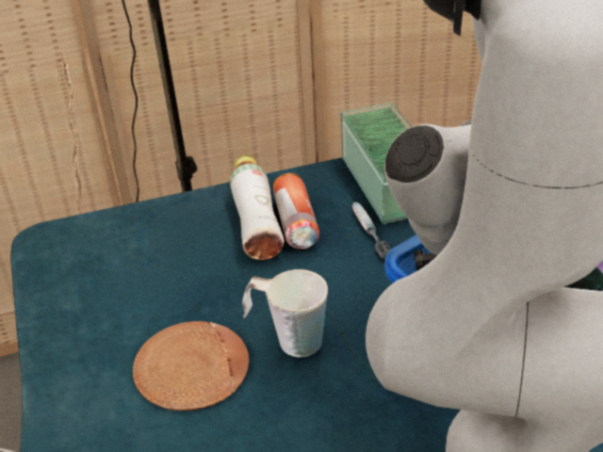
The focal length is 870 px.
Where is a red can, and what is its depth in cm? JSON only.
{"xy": [294, 202], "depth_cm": 137.3}
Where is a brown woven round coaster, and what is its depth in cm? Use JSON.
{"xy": [214, 368], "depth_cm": 117.2}
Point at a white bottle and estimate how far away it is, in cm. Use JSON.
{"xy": [254, 241], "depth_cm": 131.8}
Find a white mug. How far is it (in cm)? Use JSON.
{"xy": [294, 294], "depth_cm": 119.4}
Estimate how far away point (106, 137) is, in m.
1.95
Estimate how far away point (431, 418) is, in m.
1.09
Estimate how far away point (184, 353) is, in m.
1.20
